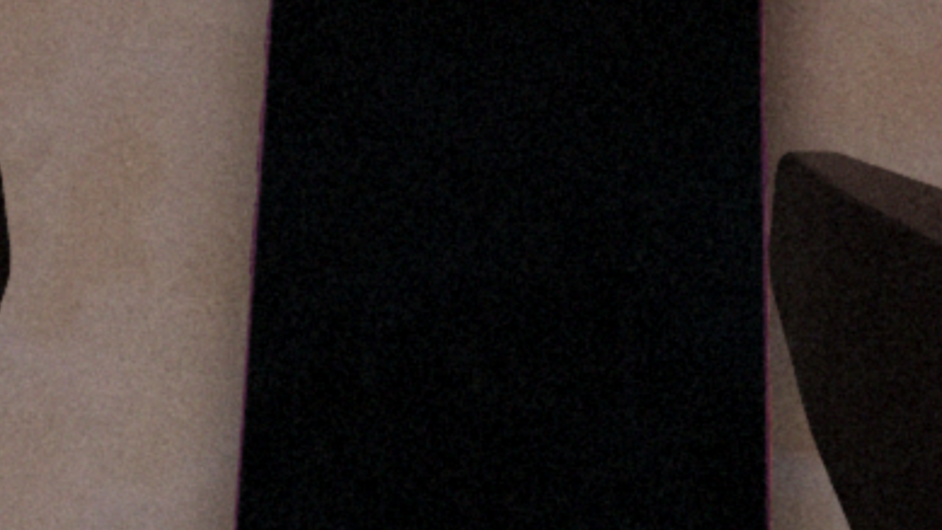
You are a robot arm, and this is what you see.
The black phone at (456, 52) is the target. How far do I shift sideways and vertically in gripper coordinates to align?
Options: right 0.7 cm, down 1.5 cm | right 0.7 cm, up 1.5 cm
right 0.7 cm, down 1.5 cm

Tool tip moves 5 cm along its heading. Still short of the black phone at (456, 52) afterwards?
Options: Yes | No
Yes

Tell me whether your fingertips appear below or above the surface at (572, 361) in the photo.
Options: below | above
above

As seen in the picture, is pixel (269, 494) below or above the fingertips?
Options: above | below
below

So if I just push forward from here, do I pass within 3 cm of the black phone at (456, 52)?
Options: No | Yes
Yes

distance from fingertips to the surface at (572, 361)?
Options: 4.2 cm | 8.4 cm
8.4 cm

